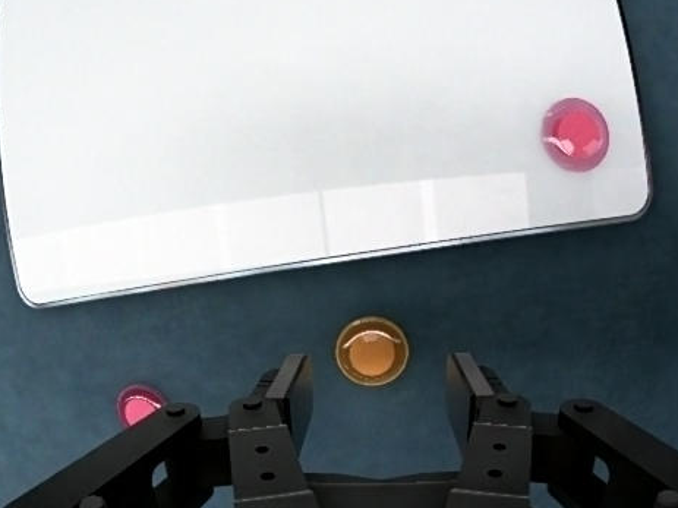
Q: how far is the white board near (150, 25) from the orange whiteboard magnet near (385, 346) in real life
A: 17.0cm
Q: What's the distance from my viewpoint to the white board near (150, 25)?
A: 17.5cm
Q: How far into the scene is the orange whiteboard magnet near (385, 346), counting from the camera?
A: 18.8cm
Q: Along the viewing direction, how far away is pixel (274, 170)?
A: 17.9cm
